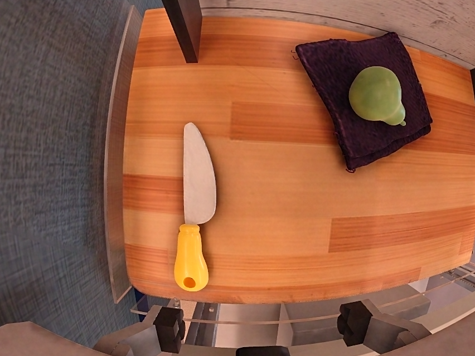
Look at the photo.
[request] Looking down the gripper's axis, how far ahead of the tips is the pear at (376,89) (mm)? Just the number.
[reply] 32
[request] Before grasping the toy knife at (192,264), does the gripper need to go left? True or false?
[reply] true
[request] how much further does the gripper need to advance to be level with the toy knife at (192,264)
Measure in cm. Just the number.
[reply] 6.1
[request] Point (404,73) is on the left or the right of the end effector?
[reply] right
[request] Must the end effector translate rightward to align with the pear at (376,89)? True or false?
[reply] true
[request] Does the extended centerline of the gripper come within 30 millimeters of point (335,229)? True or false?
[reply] false
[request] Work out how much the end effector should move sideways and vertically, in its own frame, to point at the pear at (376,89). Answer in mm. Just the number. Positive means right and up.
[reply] 74, 122
